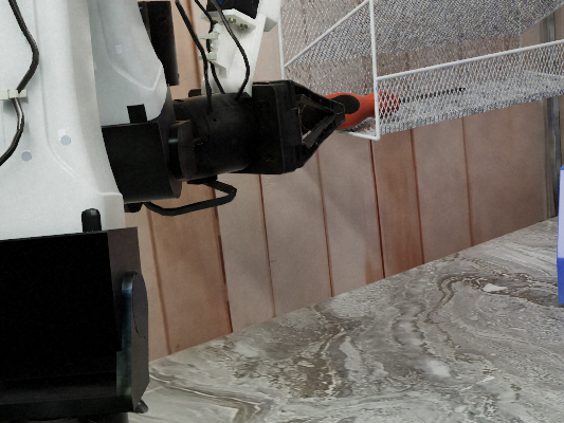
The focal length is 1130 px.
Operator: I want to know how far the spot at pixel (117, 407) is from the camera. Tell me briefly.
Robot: Close to 515 millimetres.
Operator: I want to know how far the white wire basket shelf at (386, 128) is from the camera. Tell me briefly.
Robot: Close to 930 millimetres.
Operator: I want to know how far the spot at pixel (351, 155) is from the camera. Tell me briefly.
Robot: Close to 1073 millimetres.
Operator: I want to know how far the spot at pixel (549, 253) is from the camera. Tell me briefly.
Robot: Close to 998 millimetres.
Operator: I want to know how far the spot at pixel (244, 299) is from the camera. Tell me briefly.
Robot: Close to 1009 millimetres.
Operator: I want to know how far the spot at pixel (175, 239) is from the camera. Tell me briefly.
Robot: Close to 958 millimetres.
